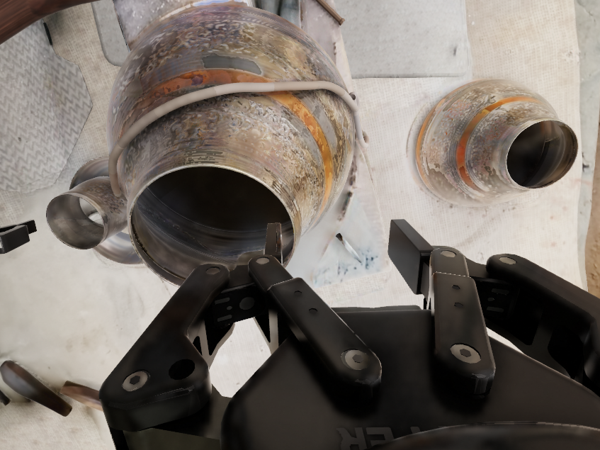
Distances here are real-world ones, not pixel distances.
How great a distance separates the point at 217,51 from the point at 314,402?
0.232m

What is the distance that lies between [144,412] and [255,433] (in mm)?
25

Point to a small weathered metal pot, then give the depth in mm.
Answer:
(493, 164), 541 mm

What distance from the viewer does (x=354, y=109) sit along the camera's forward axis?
0.298 metres

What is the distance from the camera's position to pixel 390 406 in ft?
0.227

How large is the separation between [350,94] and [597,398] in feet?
0.890

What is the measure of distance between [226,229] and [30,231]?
37.2cm

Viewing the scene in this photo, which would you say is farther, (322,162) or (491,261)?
(322,162)

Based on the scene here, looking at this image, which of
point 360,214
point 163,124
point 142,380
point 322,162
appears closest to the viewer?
point 142,380

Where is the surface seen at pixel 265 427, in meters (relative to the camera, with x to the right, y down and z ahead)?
(-0.007, 0.040, 0.064)

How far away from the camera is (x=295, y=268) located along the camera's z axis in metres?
0.447

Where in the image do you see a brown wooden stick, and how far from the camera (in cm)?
(73, 392), 80.9 cm

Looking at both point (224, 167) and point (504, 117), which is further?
point (504, 117)

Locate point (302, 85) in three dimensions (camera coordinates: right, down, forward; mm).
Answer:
(1, -102, 226)

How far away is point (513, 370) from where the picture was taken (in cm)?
7.8

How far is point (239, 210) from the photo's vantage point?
39.9 centimetres

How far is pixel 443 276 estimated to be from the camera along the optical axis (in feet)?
0.336

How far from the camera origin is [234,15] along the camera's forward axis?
24.3 centimetres

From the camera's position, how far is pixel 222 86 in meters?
0.198
